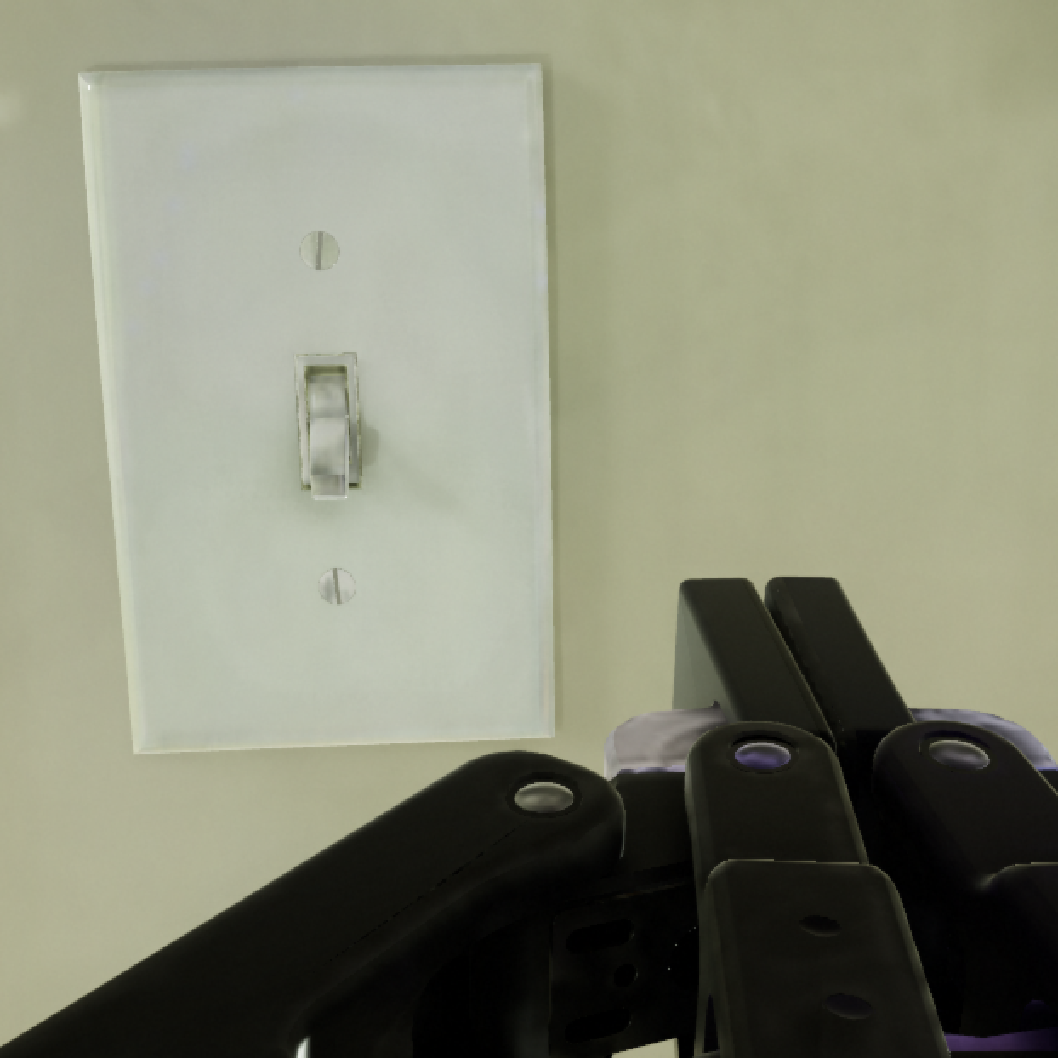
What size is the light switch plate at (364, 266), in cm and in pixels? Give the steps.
Actual size ≈ 12.2 cm
Edges: (309, 66), (331, 744)
Size in the image = √((331 − 309)² + (744 − 66)²) = 678 px
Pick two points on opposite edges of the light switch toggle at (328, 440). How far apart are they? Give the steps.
Actual size ≈ 2.3 cm
Edges: (327, 375), (330, 498)
Size in the image = √((330 − 327)² + (498 − 375)²) = 123 px
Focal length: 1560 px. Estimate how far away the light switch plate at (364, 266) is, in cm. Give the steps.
Depth = focal length × actual size / size in the image = 1560 × 12.2 / 678 = 28.1 cm
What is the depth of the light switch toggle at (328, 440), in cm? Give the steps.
Depth = focal length × actual size / size in the image = 1560 × 2.3 / 123 = 29.2 cm
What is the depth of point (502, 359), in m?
0.280
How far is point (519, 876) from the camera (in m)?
0.109
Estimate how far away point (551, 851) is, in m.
0.111
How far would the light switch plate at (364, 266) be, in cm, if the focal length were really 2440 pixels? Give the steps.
Depth = focal length × actual size / size in the image = 2440 × 12.2 / 678 = 43.9 cm
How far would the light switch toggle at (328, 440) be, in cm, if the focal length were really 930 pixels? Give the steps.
Depth = focal length × actual size / size in the image = 930 × 2.3 / 123 = 17.4 cm
